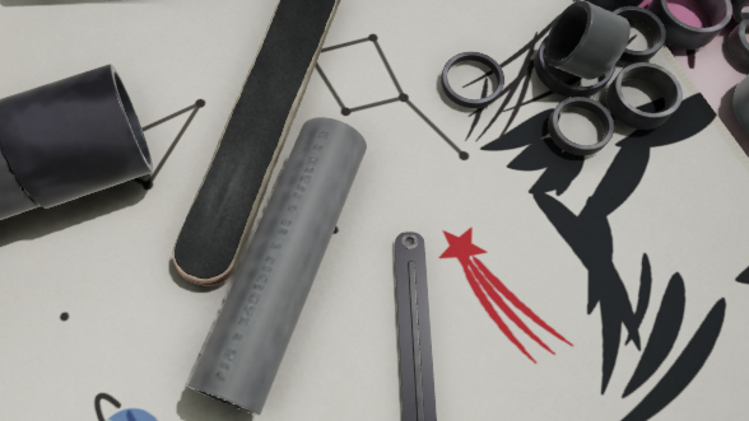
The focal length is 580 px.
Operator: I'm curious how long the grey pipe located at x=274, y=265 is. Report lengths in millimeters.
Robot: 89
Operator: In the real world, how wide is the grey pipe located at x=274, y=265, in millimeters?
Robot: 21
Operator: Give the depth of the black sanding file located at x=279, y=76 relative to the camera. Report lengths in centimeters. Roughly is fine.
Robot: 20
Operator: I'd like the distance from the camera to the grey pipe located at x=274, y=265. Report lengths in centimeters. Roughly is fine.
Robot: 16
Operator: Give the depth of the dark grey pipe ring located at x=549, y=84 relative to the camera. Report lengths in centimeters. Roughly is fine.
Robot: 20
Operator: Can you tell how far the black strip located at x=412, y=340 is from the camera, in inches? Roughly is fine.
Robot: 7
